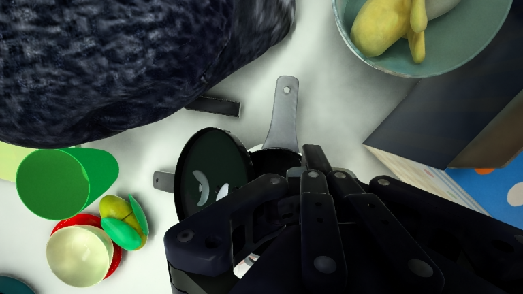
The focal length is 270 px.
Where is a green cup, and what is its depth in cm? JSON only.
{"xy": [90, 175], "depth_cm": 27.8}
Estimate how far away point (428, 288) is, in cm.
6.6
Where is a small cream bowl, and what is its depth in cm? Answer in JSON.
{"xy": [71, 246], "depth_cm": 35.5}
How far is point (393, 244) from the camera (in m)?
0.079
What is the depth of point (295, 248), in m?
0.087
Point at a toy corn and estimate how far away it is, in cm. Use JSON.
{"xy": [121, 220], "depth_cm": 32.6}
